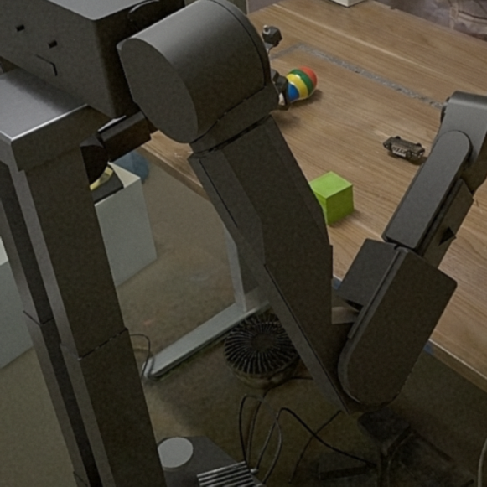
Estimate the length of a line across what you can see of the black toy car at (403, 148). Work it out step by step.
Actual size ~ 7.4 cm
Edges: (383, 142), (422, 155)
Size in pixels = sqrt((422 - 383)**2 + (155 - 142)**2) = 41 px
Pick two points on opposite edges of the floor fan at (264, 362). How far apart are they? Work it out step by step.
Actual size ~ 19.9 cm
Edges: (241, 322), (278, 386)
Size in pixels = sqrt((278 - 241)**2 + (386 - 322)**2) = 74 px
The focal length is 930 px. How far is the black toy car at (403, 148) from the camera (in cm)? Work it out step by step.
Distance = focal length * actual size / size in pixels = 930 * 7.4 / 41 = 167.9 cm
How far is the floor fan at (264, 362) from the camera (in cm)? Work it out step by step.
Distance = focal length * actual size / size in pixels = 930 * 19.9 / 74 = 250.1 cm
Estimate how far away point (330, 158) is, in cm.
161.6
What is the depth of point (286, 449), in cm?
217.5
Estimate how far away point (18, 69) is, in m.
1.112
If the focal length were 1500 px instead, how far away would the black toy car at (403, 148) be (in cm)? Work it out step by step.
Distance = focal length * actual size / size in pixels = 1500 * 7.4 / 41 = 270.7 cm
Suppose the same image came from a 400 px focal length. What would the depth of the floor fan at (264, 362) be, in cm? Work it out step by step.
Distance = focal length * actual size / size in pixels = 400 * 19.9 / 74 = 107.6 cm
